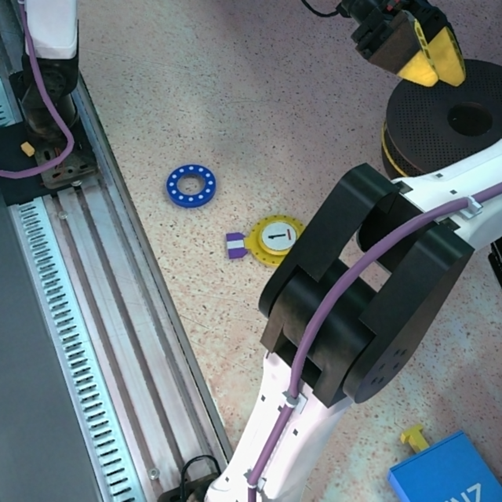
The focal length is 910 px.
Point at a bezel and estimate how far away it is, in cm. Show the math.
Position in the image: (181, 197)
Edges: (166, 185), (216, 185)
Span in the image = 216 - 166 = 50 px
True span ~ 6.2 cm
Distance from the camera = focal length * true span / span in the image = 910 * 6.2 / 50 = 112.8 cm
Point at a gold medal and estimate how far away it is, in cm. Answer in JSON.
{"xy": [241, 249], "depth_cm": 107.3}
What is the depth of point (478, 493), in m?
0.883
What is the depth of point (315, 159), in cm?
115.0
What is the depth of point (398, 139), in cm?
107.8
